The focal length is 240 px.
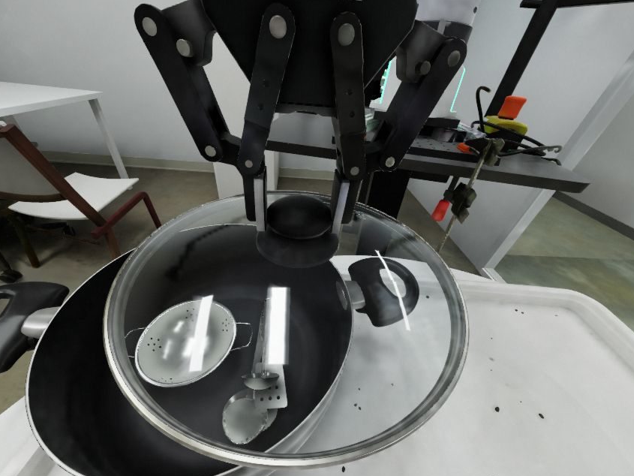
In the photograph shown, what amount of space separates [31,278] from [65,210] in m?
0.450

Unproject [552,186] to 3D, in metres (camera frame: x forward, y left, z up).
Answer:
(0.434, -0.399, 0.086)

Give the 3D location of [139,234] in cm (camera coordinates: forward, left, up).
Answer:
(150.6, 119.5, 1.7)

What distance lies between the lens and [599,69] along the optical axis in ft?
3.580

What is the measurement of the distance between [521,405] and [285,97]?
371 millimetres

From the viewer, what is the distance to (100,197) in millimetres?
1148

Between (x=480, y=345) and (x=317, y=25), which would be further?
(x=480, y=345)

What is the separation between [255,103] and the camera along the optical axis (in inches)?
4.21

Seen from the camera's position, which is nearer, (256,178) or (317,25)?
(317,25)

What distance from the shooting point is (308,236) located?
146 mm

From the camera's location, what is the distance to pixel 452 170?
439 millimetres

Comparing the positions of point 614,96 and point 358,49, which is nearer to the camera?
point 358,49

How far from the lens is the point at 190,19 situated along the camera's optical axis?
9.6cm

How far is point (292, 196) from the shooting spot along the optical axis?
0.539 feet

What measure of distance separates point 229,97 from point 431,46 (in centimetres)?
173.7

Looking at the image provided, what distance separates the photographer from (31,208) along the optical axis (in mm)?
1058

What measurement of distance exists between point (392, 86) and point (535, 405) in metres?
0.557
